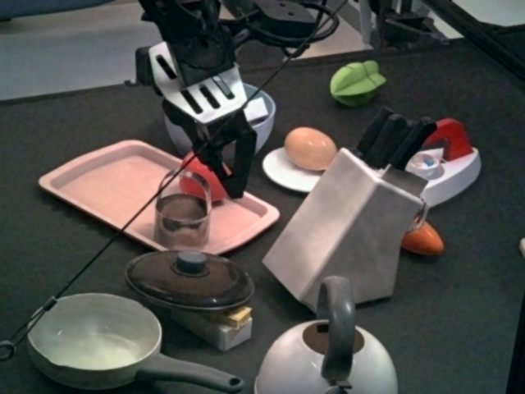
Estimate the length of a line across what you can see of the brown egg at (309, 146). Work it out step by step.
Physical size ≈ 4.3 cm
Endpoints: (298, 165), (320, 131)
Size in pixels = √((320 - 298)² + (165 - 131)²) = 40 px
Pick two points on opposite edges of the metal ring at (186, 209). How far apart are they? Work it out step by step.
Physical size ≈ 5.6 cm
Endpoints: (155, 208), (211, 211)
Size in pixels = √((211 - 155)² + (211 - 208)²) = 56 px
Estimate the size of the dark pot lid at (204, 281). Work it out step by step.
Physical size ≈ 12.0 cm
Endpoints: (124, 281), (253, 281)
Size in pixels = 253 - 124 = 129 px
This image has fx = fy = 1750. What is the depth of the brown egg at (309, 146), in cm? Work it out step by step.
Depth = focal length × physical size / size in pixels = 1750 × 4.3 / 40 = 188.1 cm
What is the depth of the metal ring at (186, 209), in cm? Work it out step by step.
Depth = focal length × physical size / size in pixels = 1750 × 5.6 / 56 = 175.0 cm
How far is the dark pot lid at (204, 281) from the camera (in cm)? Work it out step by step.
Depth = focal length × physical size / size in pixels = 1750 × 12.0 / 129 = 162.8 cm
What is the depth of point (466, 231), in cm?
179.5
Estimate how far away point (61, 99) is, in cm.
197.7
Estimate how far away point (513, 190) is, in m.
1.880
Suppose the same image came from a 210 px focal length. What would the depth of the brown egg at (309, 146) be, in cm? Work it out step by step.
Depth = focal length × physical size / size in pixels = 210 × 4.3 / 40 = 22.6 cm
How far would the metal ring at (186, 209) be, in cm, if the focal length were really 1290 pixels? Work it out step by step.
Depth = focal length × physical size / size in pixels = 1290 × 5.6 / 56 = 129.0 cm
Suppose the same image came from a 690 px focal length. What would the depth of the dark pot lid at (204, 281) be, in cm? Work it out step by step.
Depth = focal length × physical size / size in pixels = 690 × 12.0 / 129 = 64.2 cm
